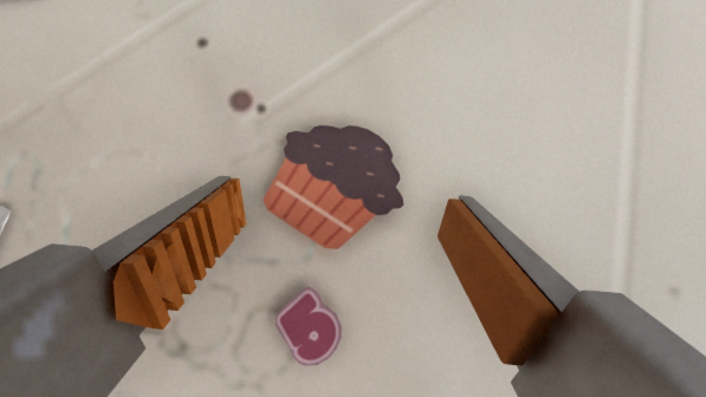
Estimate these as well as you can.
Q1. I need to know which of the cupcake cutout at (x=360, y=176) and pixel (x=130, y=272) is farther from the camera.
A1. cupcake cutout at (x=360, y=176)

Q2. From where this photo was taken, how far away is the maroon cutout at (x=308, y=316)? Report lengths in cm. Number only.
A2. 8.4

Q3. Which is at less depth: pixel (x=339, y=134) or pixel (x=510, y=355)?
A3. pixel (x=510, y=355)

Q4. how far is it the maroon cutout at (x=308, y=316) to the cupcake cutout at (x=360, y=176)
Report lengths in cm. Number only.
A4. 5.5

